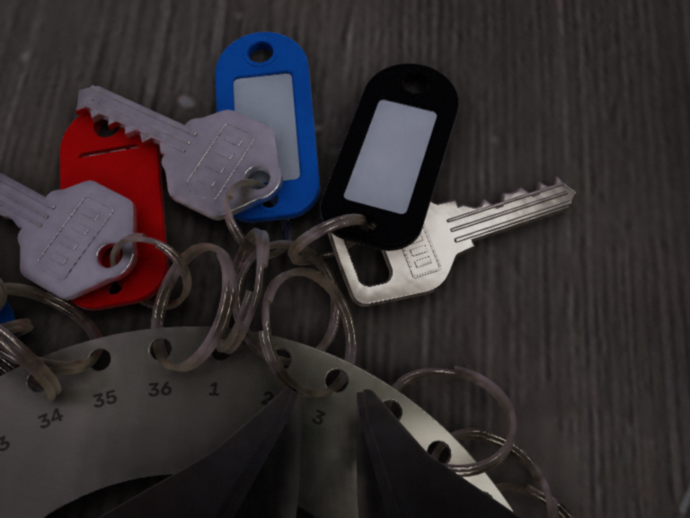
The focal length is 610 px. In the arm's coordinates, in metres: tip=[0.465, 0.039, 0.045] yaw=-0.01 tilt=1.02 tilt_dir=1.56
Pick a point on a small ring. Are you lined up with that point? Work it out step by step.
Small ring: pixel (316, 229)
Where the gripper would land if lowered straight down: (329, 408)
Error right in the image ≈ -0.002 m
Error up in the image ≈ 0.032 m
Image right, in the arm's axes = (cos(yaw), sin(yaw)) = (cos(-0.01), sin(-0.01)) = (1.000, -0.010)
Image up, in the arm's axes = (-sin(yaw), cos(yaw)) = (0.010, 1.000)
Move = error right · image right + error up · image up = -0.002 · (1.000, -0.010) + 0.032 · (0.010, 1.000) = (-0.002, 0.032) m
New position = tip + move = (0.465, 0.039) + (-0.002, 0.032) = (0.463, 0.071) m
Distance to move = √((-0.002)² + 0.032²) = 0.032 m
Lined up (within 0.02 m)? 0.032 ≥ 0.02, so no
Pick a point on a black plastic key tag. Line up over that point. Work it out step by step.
Black plastic key tag: pixel (406, 133)
Where the gripper would land if lowered straight down: (329, 408)
Error right in the image ≈ 0.017 m
Error up in the image ≈ 0.059 m
Image right, in the arm's axes = (cos(yaw), sin(yaw)) = (cos(-0.01), sin(-0.01)) = (1.000, -0.010)
Image up, in the arm's axes = (-sin(yaw), cos(yaw)) = (0.010, 1.000)
Move = error right · image right + error up · image up = 0.017 · (1.000, -0.010) + 0.059 · (0.010, 1.000) = (0.018, 0.059) m
New position = tip + move = (0.465, 0.039) + (0.018, 0.059) = (0.483, 0.098) m
Distance to move = √(0.018² + 0.059²) = 0.062 m
Lined up before moving (within 0.02 m)? 0.062 ≥ 0.02, so no
